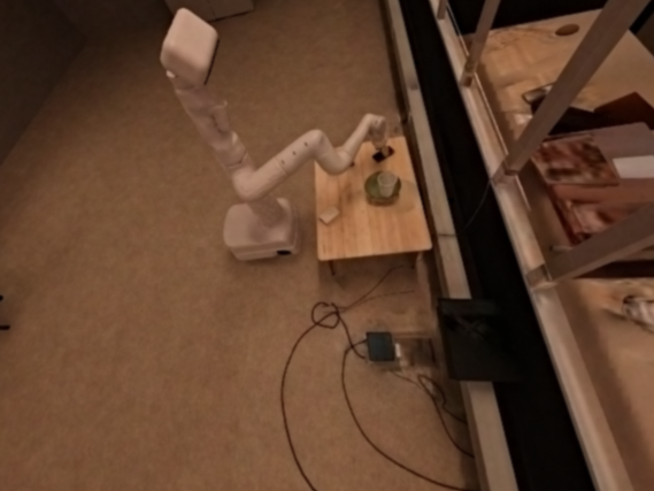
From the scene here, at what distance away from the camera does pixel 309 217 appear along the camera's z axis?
6.718 ft

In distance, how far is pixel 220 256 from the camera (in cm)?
203.2

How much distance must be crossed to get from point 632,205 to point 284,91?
9.425ft

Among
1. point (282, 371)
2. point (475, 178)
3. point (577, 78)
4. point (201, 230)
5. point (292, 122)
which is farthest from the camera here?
point (292, 122)

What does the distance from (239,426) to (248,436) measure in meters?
0.081

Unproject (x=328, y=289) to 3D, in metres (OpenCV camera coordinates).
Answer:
(0.000, 0.302, 1.784)

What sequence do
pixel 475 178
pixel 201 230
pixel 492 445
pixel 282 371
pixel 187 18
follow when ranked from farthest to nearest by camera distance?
pixel 201 230 → pixel 282 371 → pixel 475 178 → pixel 492 445 → pixel 187 18

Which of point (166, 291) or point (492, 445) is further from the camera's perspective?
point (166, 291)

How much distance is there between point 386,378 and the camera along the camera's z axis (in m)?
1.510

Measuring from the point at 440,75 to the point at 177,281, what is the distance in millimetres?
2372

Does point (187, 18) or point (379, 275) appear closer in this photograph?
point (187, 18)

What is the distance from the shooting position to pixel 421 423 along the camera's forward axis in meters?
1.401

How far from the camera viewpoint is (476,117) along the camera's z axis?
1.163 meters

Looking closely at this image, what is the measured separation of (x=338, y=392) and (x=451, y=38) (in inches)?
83.06

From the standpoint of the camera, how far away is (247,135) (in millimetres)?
2578

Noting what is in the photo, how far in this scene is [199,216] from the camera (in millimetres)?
2239

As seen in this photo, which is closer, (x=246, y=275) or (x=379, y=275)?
(x=379, y=275)

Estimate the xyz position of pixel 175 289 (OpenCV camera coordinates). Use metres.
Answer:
(-1.207, 0.342, 1.977)

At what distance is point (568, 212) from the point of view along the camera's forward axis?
94.3 centimetres

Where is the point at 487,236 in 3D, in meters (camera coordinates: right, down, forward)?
(0.713, -0.043, 1.160)

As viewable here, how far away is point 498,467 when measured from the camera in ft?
3.177

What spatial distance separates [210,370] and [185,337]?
0.322 meters

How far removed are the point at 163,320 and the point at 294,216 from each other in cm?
126.0
